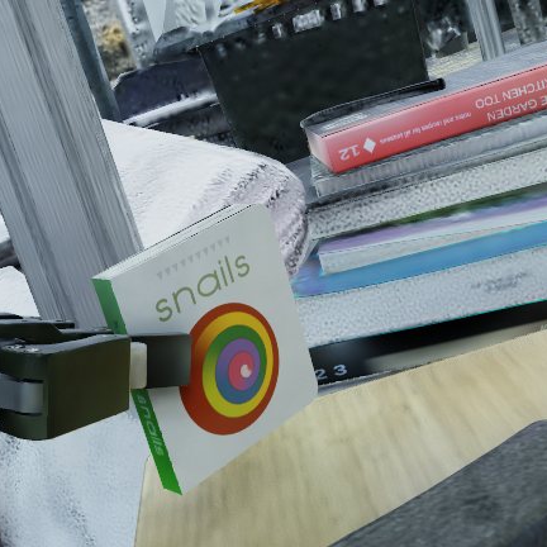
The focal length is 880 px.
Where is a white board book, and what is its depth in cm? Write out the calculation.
Position in the image: (247, 312)
Edge pixels: (176, 233), (249, 446)
Span in the image = sqrt((249 - 176)**2 + (446 - 233)**2) = 225 px
True span ~ 10.2 cm
Depth = focal length * true span / span in the image = 880 * 10.2 / 225 = 39.9 cm
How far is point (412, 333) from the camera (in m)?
0.62
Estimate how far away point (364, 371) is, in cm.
63.3
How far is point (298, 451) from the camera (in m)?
0.45
